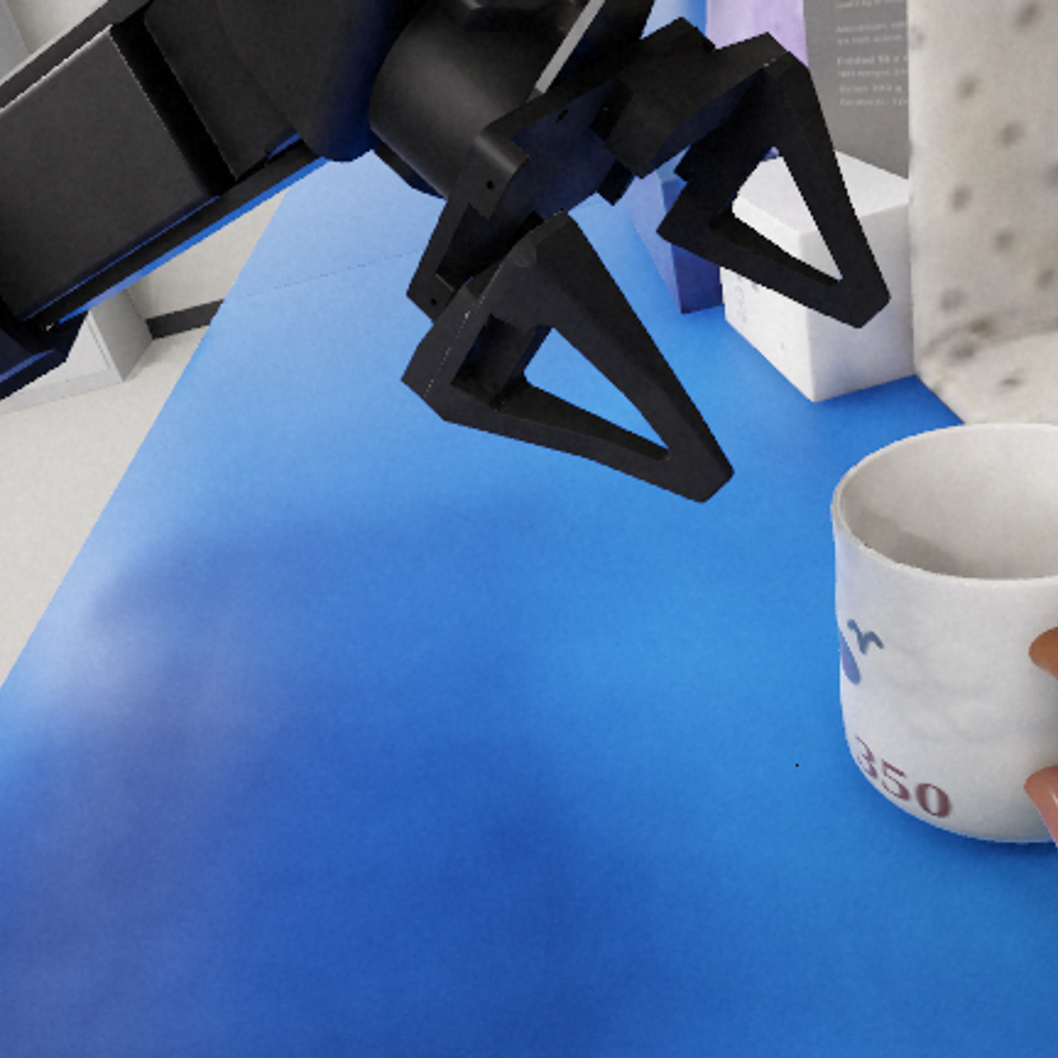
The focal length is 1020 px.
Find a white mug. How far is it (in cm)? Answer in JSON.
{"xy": [951, 606], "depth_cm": 24.9}
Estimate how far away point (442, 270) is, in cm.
28.3
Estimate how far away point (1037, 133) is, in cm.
44.5
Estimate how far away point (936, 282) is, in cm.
48.3
